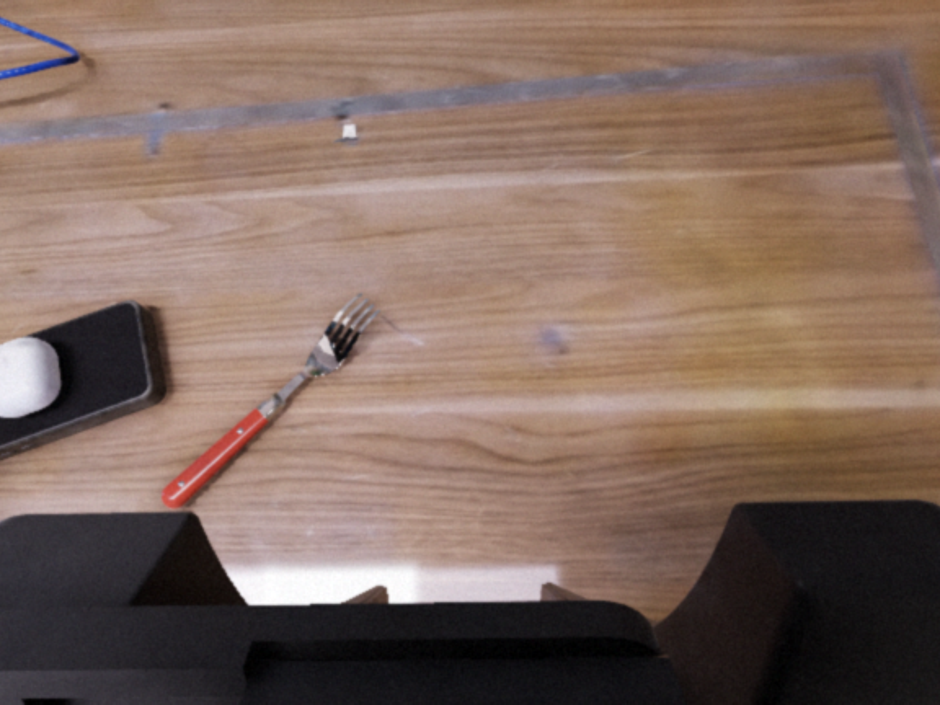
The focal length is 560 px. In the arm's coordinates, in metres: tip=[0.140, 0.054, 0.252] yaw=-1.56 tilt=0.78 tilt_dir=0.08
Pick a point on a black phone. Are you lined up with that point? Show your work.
Black phone: at (106, 345)
Spot straight below the gripper: (486, 560)
Offset right in the picture ≈ -0.262 m
Offset up in the picture ≈ 0.148 m
Picture right, in the arm's axes = (cos(yaw), sin(yaw)) = (cos(-1.56), sin(-1.56)) = (0.011, -1.000)
Picture up, in the arm's axes = (-sin(yaw), cos(yaw)) = (1.000, 0.011)
Move = offset right * picture right + offset up * picture up = -0.262 * (0.011, -1.000) + 0.148 * (1.000, 0.011) = (0.145, 0.264) m
New position = tip + move = (0.140, 0.054) + (0.145, 0.264) = (0.285, 0.318) m
Distance to move = sqrt(0.145^2 + 0.264^2) = 0.301 m
Lined up (within 0.02 m)? 0.301 >= 0.02, so no
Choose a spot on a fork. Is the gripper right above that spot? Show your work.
Fork: at (178, 490)
Spot straight below the gripper: (486, 560)
Offset right in the picture ≈ -0.200 m
Offset up in the picture ≈ 0.047 m
Picture right, in the arm's axes = (cos(yaw), sin(yaw)) = (cos(-1.56), sin(-1.56)) = (0.011, -1.000)
Picture up, in the arm's axes = (-sin(yaw), cos(yaw)) = (1.000, 0.011)
Move = offset right * picture right + offset up * picture up = -0.200 * (0.011, -1.000) + 0.047 * (1.000, 0.011) = (0.045, 0.201) m
New position = tip + move = (0.140, 0.054) + (0.045, 0.201) = (0.185, 0.255) m
Distance to move = sqrt(0.045^2 + 0.201^2) = 0.206 m
Lined up (within 0.02 m)? 0.206 >= 0.02, so no
